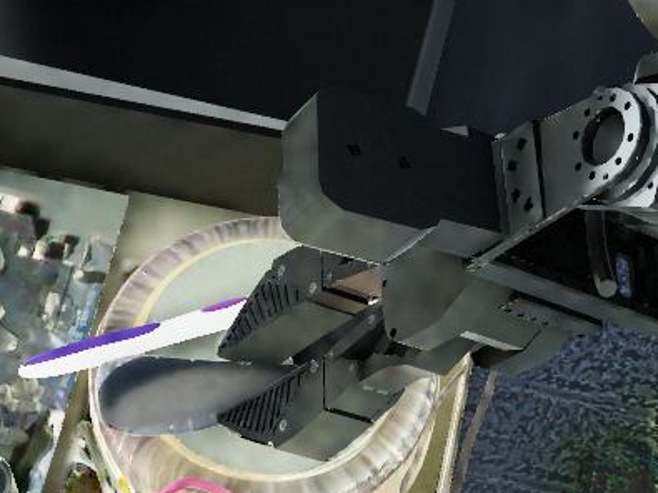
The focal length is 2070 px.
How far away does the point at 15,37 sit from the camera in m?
1.644

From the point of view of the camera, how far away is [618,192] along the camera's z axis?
678mm

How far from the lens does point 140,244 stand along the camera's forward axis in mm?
1038

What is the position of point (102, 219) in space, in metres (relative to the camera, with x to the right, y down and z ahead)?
(-0.112, -0.014, 1.023)

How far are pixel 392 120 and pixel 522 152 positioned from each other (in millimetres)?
47

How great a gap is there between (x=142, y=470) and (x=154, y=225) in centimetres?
17.1

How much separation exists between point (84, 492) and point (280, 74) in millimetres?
710

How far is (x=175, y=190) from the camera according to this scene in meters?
1.045

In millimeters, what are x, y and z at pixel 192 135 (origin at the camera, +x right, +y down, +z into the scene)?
(-66, -53, 994)

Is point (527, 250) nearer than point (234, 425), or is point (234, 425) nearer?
point (527, 250)

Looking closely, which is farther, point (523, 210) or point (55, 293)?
point (55, 293)

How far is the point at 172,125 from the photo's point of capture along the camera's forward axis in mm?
990

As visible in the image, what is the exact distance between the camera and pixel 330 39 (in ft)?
5.409

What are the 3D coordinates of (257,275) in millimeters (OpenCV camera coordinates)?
(-33, 13, 951)

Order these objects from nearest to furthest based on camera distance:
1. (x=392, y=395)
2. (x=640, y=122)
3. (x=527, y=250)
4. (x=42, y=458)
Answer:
(x=640, y=122) < (x=527, y=250) < (x=392, y=395) < (x=42, y=458)

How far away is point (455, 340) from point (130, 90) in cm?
37.5

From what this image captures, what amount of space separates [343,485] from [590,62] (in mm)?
1168

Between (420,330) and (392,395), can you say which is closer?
(420,330)

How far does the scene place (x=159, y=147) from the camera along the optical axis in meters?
1.011

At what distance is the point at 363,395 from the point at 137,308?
171 millimetres

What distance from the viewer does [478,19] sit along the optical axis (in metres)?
2.035

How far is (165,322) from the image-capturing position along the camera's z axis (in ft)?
3.039

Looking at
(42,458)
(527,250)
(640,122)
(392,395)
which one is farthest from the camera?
(42,458)
